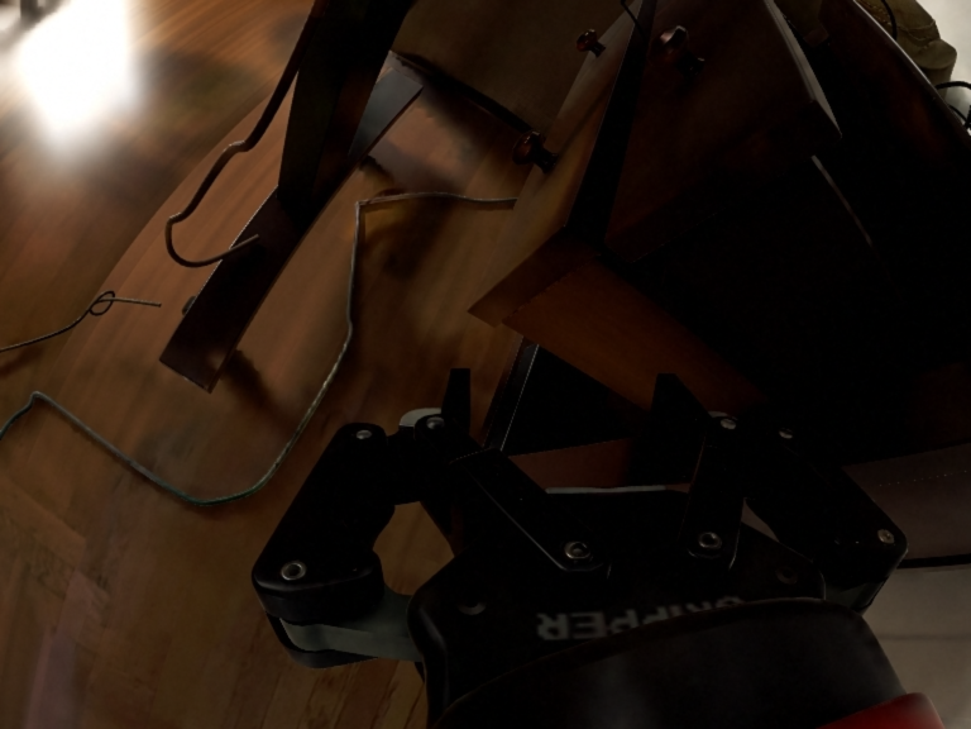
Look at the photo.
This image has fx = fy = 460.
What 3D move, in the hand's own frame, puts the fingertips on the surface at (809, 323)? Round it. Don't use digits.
right by five inches; up by one inch; forward by one inch

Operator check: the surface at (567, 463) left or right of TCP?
right

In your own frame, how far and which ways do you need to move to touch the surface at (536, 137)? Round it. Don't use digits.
left by zero inches; up by four inches; forward by five inches

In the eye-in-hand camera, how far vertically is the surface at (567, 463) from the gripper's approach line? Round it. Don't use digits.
down by six inches

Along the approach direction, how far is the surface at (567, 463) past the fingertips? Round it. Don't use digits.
six inches

